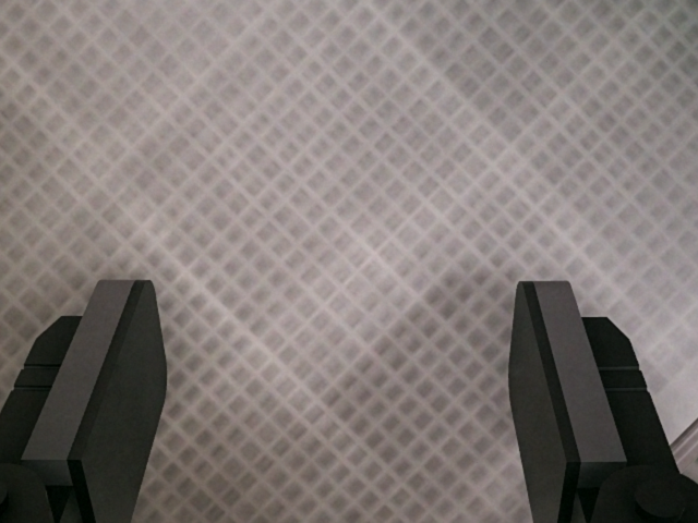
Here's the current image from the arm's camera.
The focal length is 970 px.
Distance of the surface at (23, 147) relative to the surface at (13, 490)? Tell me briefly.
It's about 0.064 metres.
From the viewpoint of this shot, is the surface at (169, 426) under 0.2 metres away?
yes
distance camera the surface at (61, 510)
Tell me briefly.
Close to 0.106 metres.
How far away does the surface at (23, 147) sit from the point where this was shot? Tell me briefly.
I'd estimate 0.148 metres.
